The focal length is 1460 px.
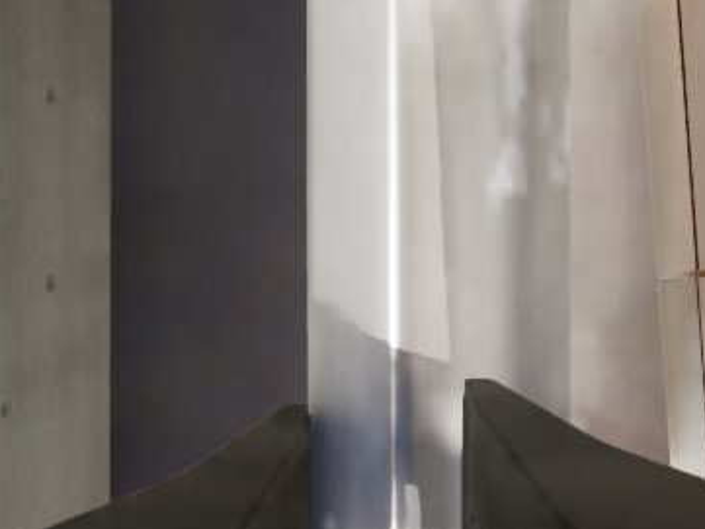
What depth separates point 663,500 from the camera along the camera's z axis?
0.264 feet

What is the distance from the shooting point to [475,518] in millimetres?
116

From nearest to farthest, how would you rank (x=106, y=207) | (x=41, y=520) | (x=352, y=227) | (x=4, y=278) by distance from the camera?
(x=352, y=227) → (x=4, y=278) → (x=41, y=520) → (x=106, y=207)

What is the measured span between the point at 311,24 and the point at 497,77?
23mm

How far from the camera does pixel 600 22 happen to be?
14.3 centimetres

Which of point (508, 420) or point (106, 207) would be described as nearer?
point (508, 420)

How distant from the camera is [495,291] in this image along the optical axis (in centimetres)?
14.1

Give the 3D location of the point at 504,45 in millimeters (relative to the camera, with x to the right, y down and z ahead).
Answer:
(15, -21, 142)

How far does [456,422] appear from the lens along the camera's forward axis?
0.14 m

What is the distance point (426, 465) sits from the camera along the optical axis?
0.424ft

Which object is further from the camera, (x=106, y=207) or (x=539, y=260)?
(x=106, y=207)

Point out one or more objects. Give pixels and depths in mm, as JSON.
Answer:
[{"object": "rectangular block", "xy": [696, 447], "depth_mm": 126}]

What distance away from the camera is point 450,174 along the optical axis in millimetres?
133

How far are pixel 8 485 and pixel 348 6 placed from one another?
0.47 metres

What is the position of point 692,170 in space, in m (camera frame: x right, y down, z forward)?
(0.028, -0.008, 0.119)

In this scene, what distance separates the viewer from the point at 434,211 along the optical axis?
0.428 feet

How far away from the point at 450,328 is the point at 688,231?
0.02 meters
